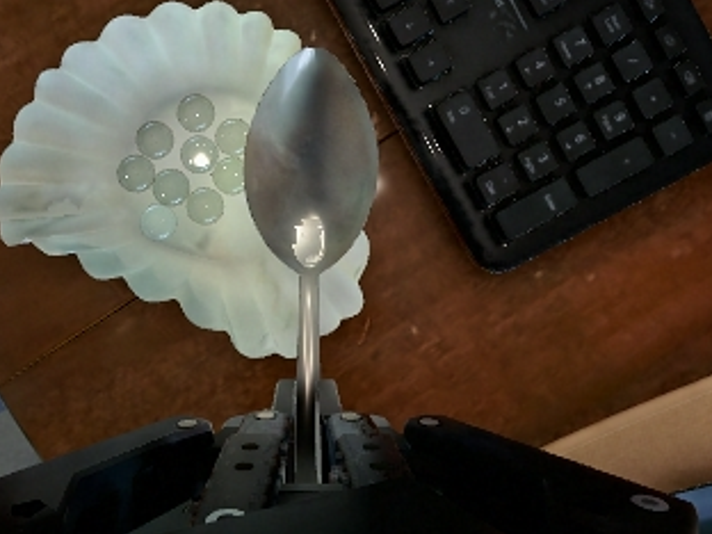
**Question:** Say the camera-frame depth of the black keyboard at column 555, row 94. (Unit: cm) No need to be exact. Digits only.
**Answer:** 26

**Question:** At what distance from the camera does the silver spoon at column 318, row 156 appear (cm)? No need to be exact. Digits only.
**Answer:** 18

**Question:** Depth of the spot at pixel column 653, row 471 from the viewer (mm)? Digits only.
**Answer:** 290

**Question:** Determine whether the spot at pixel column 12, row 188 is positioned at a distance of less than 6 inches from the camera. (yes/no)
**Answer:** No

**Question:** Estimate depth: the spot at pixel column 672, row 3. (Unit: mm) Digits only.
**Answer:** 262

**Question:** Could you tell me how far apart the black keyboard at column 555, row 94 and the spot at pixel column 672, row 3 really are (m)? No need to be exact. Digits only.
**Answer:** 0.07

